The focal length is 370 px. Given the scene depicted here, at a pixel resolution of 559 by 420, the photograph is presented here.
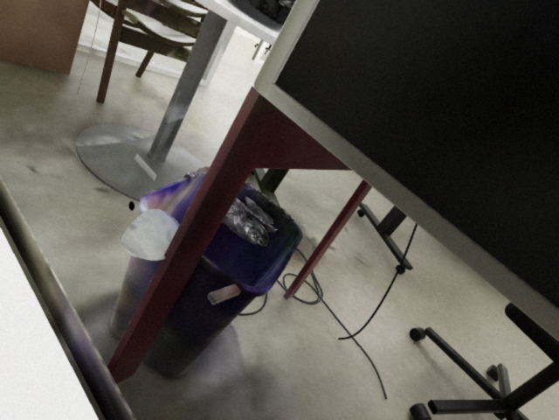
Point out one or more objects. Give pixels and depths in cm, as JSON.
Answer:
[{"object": "swivel chair", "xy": [548, 375], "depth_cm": 124.3}]

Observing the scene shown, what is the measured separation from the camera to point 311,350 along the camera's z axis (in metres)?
1.23

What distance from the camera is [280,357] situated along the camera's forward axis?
1.13 m

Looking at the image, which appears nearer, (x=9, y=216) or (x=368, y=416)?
(x=9, y=216)

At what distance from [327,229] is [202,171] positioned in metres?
1.23

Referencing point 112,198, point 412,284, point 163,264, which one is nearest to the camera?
point 163,264

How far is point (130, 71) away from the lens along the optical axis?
96.16 inches

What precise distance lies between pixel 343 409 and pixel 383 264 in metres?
1.10

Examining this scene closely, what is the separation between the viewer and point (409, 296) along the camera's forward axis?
6.355ft

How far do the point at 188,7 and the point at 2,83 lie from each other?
3.153 feet

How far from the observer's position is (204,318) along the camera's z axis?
2.493 ft

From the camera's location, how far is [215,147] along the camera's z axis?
216.7cm

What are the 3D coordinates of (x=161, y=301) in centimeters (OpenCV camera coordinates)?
(-22.5, 17.4, 69.9)

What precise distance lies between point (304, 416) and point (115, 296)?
2.005ft

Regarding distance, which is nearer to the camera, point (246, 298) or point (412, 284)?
point (246, 298)

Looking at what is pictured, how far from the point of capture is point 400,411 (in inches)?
47.87

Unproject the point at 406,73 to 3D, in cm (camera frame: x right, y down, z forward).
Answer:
(13.1, -14.0, 37.8)

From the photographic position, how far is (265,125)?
545 millimetres
